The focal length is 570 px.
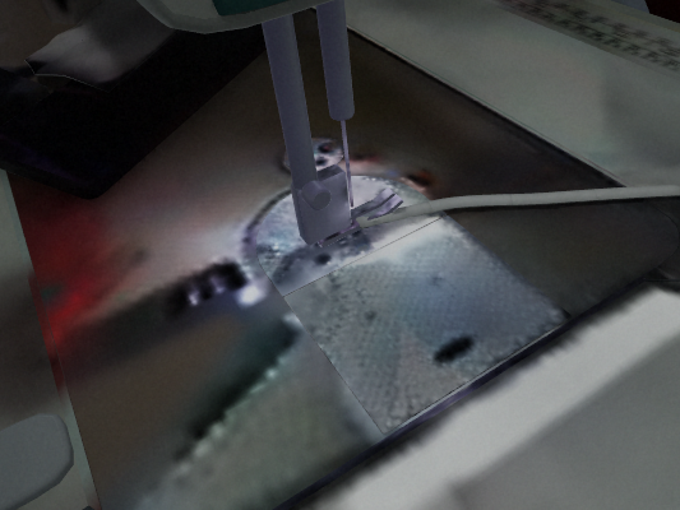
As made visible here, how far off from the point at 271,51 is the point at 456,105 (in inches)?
4.84

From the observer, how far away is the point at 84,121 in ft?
0.785

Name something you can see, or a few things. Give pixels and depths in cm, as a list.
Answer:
- white cord (643, 194): 17.9 cm
- sewing machine (249, 300): 16.8 cm

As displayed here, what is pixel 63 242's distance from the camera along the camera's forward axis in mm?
196

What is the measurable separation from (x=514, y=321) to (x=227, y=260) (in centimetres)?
8.9

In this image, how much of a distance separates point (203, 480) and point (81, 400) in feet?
0.141

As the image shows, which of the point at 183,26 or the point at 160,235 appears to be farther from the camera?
the point at 160,235

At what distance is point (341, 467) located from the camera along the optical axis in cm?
12.8

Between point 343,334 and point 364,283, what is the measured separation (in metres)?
0.019

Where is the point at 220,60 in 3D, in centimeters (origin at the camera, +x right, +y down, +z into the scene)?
(-5.7, -9.2, 26.9)

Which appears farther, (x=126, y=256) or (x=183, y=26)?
(x=126, y=256)

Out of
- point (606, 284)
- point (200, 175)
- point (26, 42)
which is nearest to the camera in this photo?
point (606, 284)

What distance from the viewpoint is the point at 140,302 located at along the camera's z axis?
0.562ft

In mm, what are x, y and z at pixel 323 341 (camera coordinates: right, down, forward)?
(-4, 23, 154)

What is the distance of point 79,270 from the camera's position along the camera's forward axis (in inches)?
7.26

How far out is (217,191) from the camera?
208mm

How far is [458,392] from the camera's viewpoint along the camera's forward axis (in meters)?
0.139

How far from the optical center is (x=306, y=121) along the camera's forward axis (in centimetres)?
14.5
